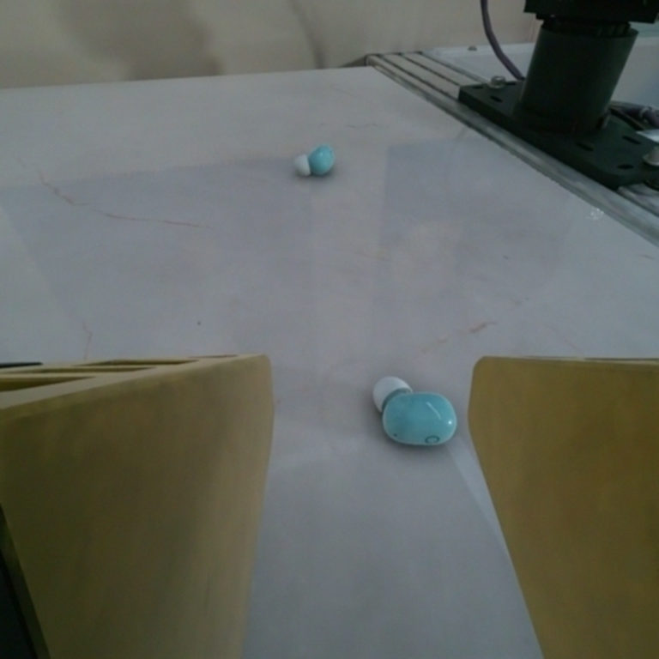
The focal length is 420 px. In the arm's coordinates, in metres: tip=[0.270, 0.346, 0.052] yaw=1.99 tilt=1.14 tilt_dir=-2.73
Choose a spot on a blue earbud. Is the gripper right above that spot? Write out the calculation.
Blue earbud: pixel (403, 406)
Spot straight below the gripper: (358, 510)
Offset right in the image: about 0.014 m
Offset up in the image: about 0.023 m
Image right, in the arm's axes = (cos(yaw), sin(yaw)) = (cos(1.99), sin(1.99)) = (-0.407, 0.913)
Image up, in the arm's axes = (-sin(yaw), cos(yaw)) = (-0.913, -0.407)
Move = offset right * image right + offset up * image up = 0.014 * (-0.407, 0.913) + 0.023 * (-0.913, -0.407) = (-0.027, 0.003) m
Goal = tip + move = (0.270, 0.346) + (-0.027, 0.003) = (0.243, 0.349) m
Length of the move = sqrt((-0.027)^2 + 0.003^2) = 0.027 m
Lined up (within 0.02 m)? 0.027 >= 0.02, so no
